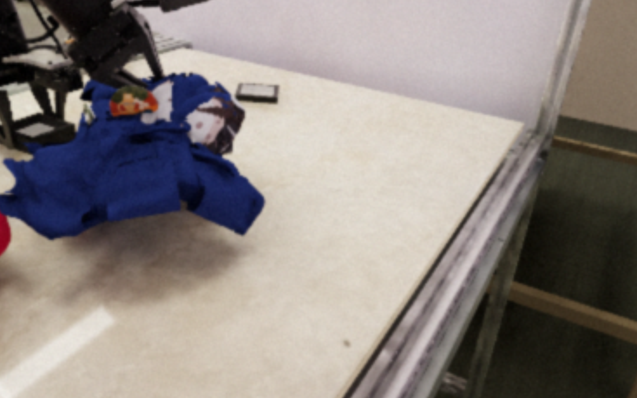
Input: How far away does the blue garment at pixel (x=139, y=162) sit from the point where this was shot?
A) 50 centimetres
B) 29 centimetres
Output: A)
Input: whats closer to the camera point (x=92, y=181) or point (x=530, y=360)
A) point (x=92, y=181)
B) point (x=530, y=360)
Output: A)
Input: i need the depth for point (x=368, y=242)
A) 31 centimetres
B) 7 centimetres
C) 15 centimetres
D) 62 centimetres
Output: D)
